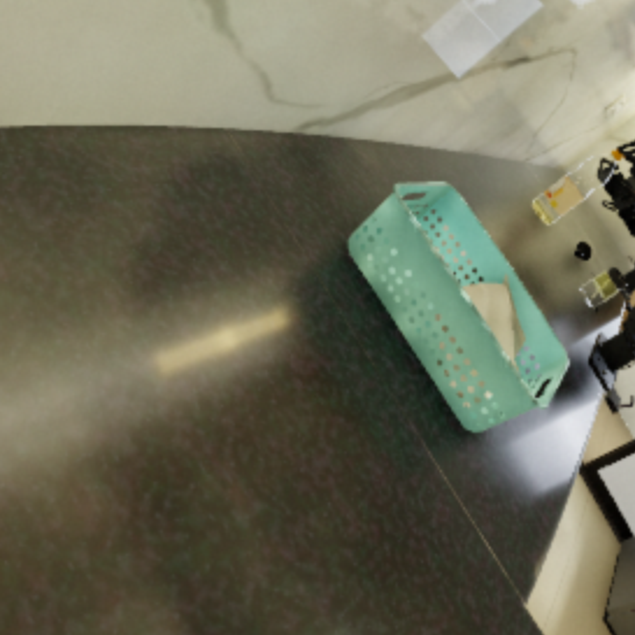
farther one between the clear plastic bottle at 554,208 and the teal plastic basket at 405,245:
the clear plastic bottle
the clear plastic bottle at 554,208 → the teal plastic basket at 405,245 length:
925 mm
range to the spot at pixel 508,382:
464 mm
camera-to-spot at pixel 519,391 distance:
459 mm
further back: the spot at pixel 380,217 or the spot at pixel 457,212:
the spot at pixel 457,212
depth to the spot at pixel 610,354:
875 mm
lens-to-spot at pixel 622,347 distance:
859 mm
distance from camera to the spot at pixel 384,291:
523 mm
